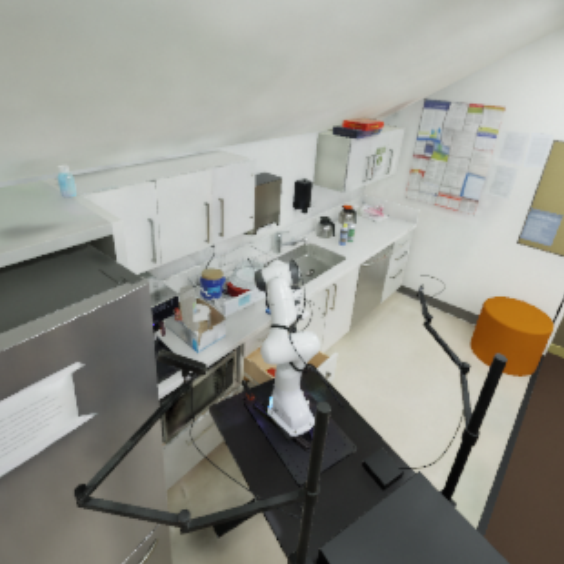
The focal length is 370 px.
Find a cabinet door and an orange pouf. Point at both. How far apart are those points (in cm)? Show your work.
Cabinet door: pixel (230, 191), depth ≈ 214.9 cm
Orange pouf: pixel (510, 333), depth ≈ 299.7 cm
Offset across the image ≈ 243.1 cm
Depth offset = 299.7 - 214.9 = 84.8 cm
Total distance = sqrt(offset across the image^2 + depth offset^2) = sqrt(243.1^2 + 84.8^2) = 257.5 cm
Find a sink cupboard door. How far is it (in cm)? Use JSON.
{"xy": [341, 324], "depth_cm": 323.1}
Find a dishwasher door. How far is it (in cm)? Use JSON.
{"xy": [368, 270], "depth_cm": 327.1}
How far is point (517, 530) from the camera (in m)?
2.06
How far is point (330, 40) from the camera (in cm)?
140.5
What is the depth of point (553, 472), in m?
2.37
